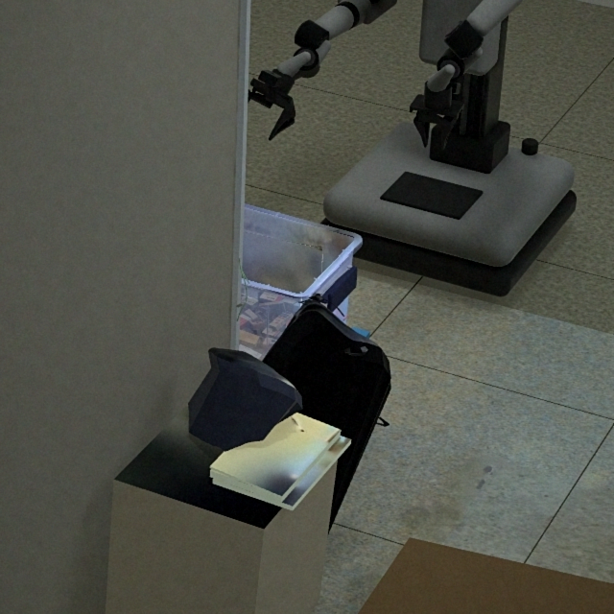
ok so the spot at pixel (567, 174) and the dark angular block located at (218, 410), which one is further away from the camera in this shot
Use a full sentence.
From the camera's viewpoint, the farther of the spot at pixel (567, 174) and the dark angular block located at (218, 410) is the spot at pixel (567, 174).

How far is the spot at pixel (567, 174) to the spot at pixel (411, 175)? Use a full sentence.
The segment joining the spot at pixel (567, 174) and the spot at pixel (411, 175) has a length of 0.39 metres.

Guess how far the spot at pixel (120, 480) is from the lens. Use a full sentence.
The distance from the camera to the spot at pixel (120, 480) comes out to 3.77 metres.

Give the depth of the spot at pixel (411, 175) relative to the camera. Use a full sentence.
From where the picture was taken, the spot at pixel (411, 175) is about 5.15 metres away.

If I'm looking through this camera, how far away is the spot at pixel (371, 349)? Use a full sentence.
Relative to the camera, the spot at pixel (371, 349) sits at a depth of 4.04 metres.

The spot at pixel (461, 284) or the spot at pixel (279, 408), which one's closer? Use a full sentence.
In the comparison between the spot at pixel (279, 408) and the spot at pixel (461, 284), the closer to the camera is the spot at pixel (279, 408).

What is the distance between the camera and the spot at pixel (268, 75)? Use a full sentence.
The range from the camera to the spot at pixel (268, 75) is 4.78 metres.

